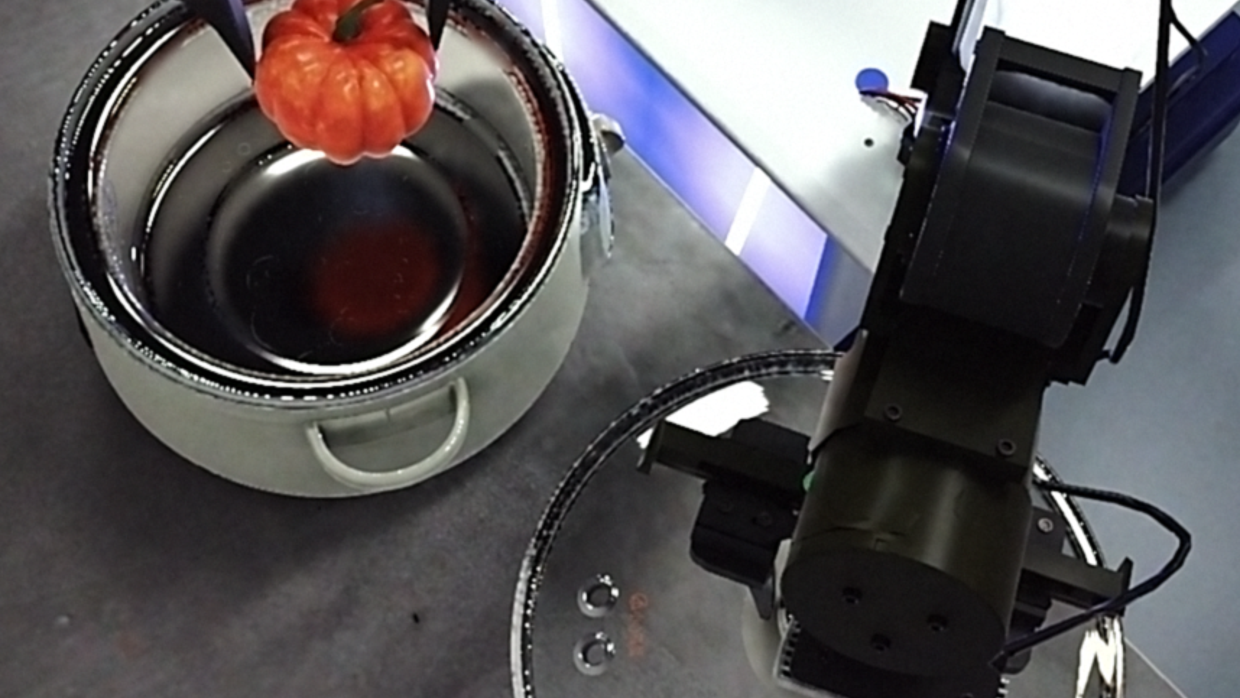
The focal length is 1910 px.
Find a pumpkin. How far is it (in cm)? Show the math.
Location: (344, 51)
Edges: (280, 128), (412, 15)
Size in the image = √((412 - 280)² + (128 - 15)²) = 174 px
Real size ≈ 7.6 cm
Distance from the camera = focal length · real size / size in the image = 1910 · 7.6 / 174 = 83.4 cm
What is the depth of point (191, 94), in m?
0.945
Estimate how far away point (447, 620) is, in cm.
91.1
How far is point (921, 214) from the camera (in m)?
0.495
